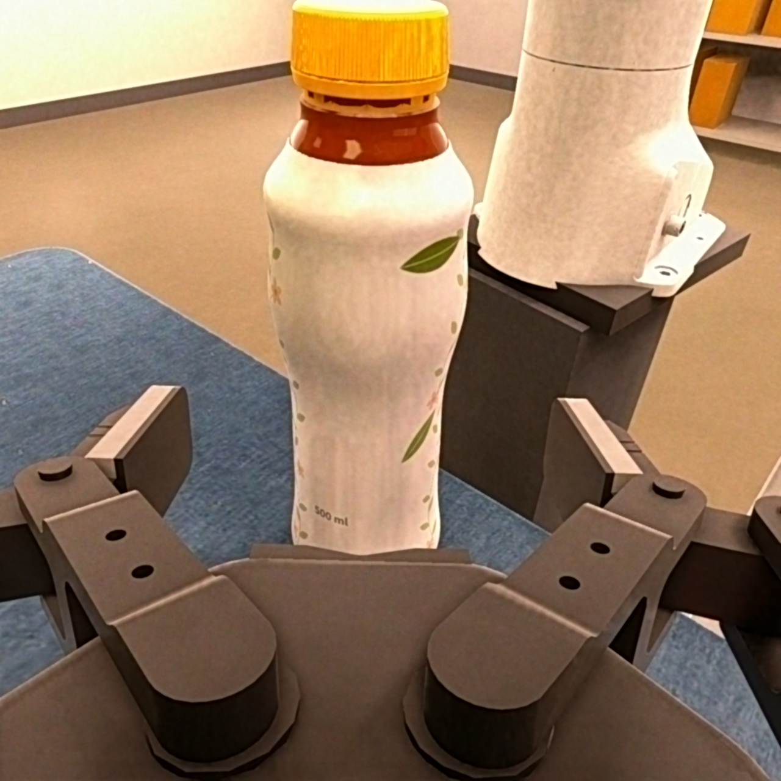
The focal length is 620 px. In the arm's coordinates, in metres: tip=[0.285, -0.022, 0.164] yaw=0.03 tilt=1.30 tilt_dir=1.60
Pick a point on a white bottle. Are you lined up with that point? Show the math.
White bottle: pixel (361, 274)
Where the gripper would land if it went straight down: (367, 674)
Gap right in the picture ≈ -0.003 m
Gap up in the picture ≈ 0.028 m
Picture right, in the arm's axes = (cos(yaw), sin(yaw)) = (cos(0.03), sin(0.03)) = (1.000, 0.030)
Picture up, in the arm's axes = (-sin(yaw), cos(yaw)) = (-0.030, 1.000)
Move = gap right * picture right + gap up * picture up = -0.003 * (1.000, 0.030) + 0.028 * (-0.030, 1.000) = (-0.004, 0.028) m
New position = tip + move = (0.285, -0.022) + (-0.004, 0.028) = (0.281, 0.006) m
Distance to move = sqrt((-0.004)^2 + 0.028^2) = 0.028 m
Lined up (within 0.02 m)? 0.028 >= 0.02, so no
